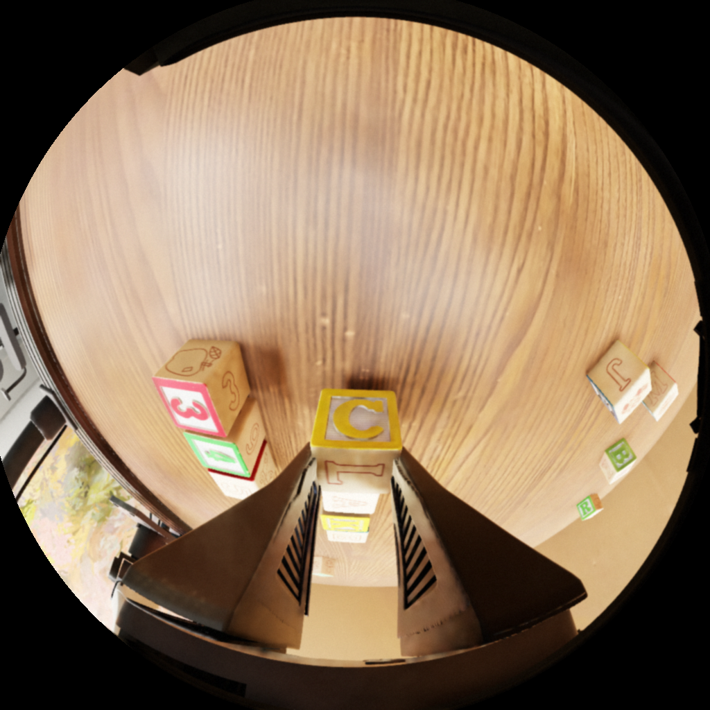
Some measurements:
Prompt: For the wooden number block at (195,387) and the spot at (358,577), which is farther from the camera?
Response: spot at (358,577)

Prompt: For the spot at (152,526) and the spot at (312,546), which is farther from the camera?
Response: spot at (152,526)

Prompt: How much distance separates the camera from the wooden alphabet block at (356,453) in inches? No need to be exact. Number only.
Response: 3

